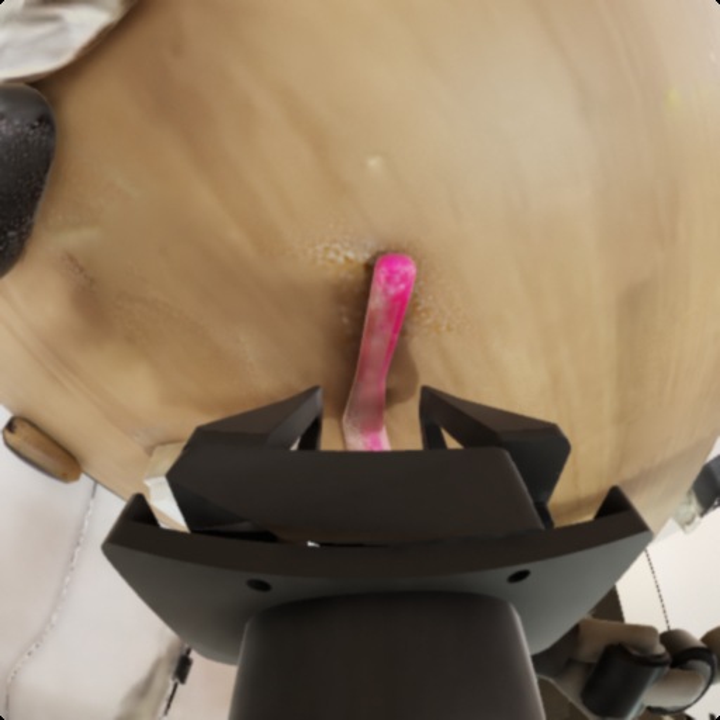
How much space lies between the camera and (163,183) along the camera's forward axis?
0.09 meters

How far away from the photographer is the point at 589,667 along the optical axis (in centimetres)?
14.7

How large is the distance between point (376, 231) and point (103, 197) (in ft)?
0.33

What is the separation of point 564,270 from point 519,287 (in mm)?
20

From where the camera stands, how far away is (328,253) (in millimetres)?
113

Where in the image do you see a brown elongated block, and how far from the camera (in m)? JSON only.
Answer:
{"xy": [20, 442], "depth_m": 0.166}

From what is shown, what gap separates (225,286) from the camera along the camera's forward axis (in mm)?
120

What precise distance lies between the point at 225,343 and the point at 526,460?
11.9 centimetres

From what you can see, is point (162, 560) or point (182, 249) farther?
point (182, 249)

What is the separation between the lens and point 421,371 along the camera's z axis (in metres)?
0.15

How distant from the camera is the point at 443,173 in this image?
95 mm

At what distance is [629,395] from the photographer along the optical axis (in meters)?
0.16

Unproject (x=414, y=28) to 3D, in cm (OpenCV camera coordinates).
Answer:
(1.5, -9.3, 6.6)

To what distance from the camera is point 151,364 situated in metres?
0.14

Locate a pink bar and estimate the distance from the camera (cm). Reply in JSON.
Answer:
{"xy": [357, 422], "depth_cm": 15.6}

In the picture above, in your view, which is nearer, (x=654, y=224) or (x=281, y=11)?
(x=281, y=11)

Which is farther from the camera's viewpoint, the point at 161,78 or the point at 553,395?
the point at 553,395

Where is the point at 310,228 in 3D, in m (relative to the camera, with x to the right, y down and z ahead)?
(-0.016, -0.043, 0.107)

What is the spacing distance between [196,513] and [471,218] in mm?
114
